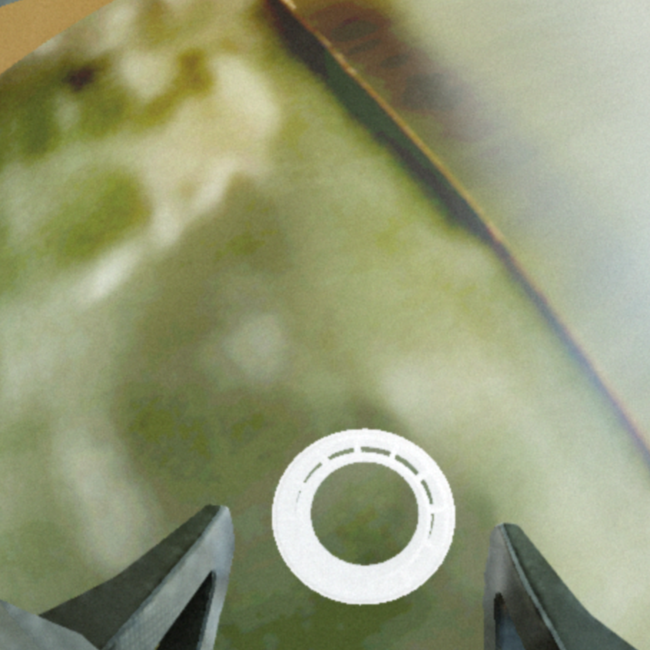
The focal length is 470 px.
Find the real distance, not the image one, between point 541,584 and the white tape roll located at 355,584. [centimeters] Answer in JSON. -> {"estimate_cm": 4.1}
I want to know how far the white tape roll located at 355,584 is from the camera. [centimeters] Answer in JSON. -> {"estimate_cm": 9.3}
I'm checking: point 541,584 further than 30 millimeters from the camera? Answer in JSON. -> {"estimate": true}
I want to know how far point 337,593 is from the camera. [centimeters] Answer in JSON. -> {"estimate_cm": 8.4}
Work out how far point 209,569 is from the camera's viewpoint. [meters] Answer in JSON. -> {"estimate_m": 0.085}
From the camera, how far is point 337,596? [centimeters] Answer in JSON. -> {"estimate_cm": 8.4}
